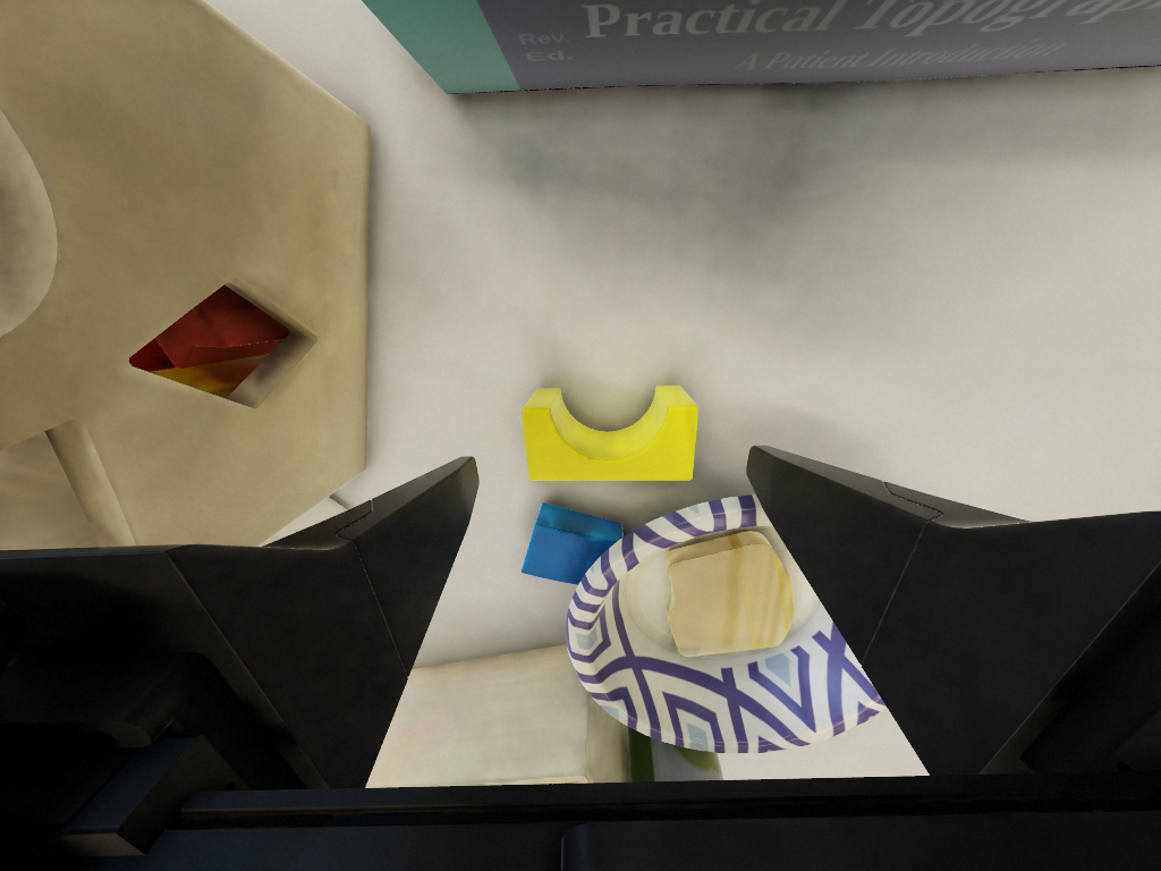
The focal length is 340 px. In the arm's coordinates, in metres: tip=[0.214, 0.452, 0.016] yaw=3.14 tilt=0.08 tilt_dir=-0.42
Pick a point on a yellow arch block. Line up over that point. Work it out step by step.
Yellow arch block: pixel (556, 448)
Spot straight below the gripper: (610, 422)
Error right in the picture ≈ -0.020 m
Error up in the picture ≈ 0.002 m
Picture right, in the arm's axes = (cos(yaw), sin(yaw)) = (cos(3.14), sin(3.14)) = (-1.000, 0.002)
Picture up, in the arm's axes = (-sin(yaw), cos(yaw)) = (-0.002, -1.000)
Move = error right × picture right + error up × picture up = -0.020 × (-1.000, 0.002) + 0.002 × (-0.002, -1.000) = (0.020, -0.002) m
New position = tip + move = (0.214, 0.452) + (0.020, -0.002) = (0.234, 0.450) m
Distance to move = √(0.020² + (-0.002)²) = 0.02010 m
Lined up already (within 0.02 m)? 0.02010 ≥ 0.02, so no
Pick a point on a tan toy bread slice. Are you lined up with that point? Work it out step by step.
Tan toy bread slice: pixel (734, 569)
Spot straight below the gripper: (610, 422)
Error right in the picture ≈ 0.057 m
Error up in the picture ≈ -0.069 m
Picture right, in the arm's axes = (cos(yaw), sin(yaw)) = (cos(3.14), sin(3.14)) = (-1.000, 0.002)
Picture up, in the arm's axes = (-sin(yaw), cos(yaw)) = (-0.002, -1.000)
Move = error right × picture right + error up × picture up = 0.057 × (-1.000, 0.002) + (-0.069) × (-0.002, -1.000) = (-0.057, 0.069) m
New position = tip + move = (0.214, 0.452) + (-0.057, 0.069) = (0.157, 0.521) m
Distance to move = √((-0.057)² + 0.069²) = 0.089 m
Lined up (within 0.02 m)? 0.089 ≥ 0.02, so no
